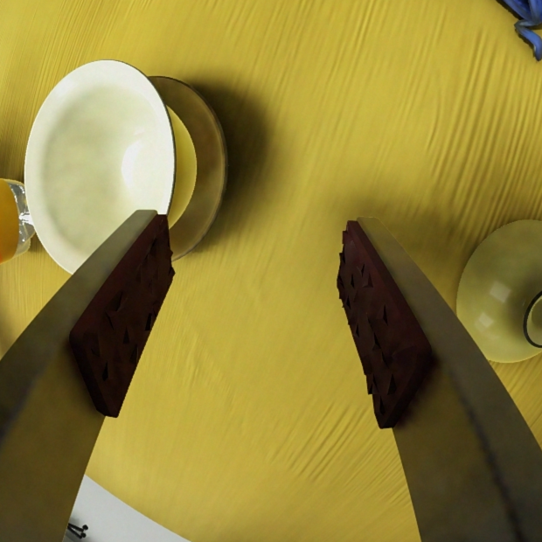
Query: The teacup lid at (513, 279) is how far from the camera? Answer in a sentence.
Result: In camera coordinates, the teacup lid at (513, 279) has a depth of 11.8 cm.
Query: Between the spot at pixel (363, 475) and the spot at pixel (190, 27), what's closest to the camera? Answer in a sentence.
Result: Of the spot at pixel (363, 475) and the spot at pixel (190, 27), the one in front from the camera's view is the spot at pixel (190, 27).
Query: Order the spot at pixel (498, 281) and the spot at pixel (150, 156) by distance to the camera: which is closest? Answer in a sentence.
Result: Checking the spot at pixel (498, 281) against the spot at pixel (150, 156), the one with less depth is the spot at pixel (498, 281).
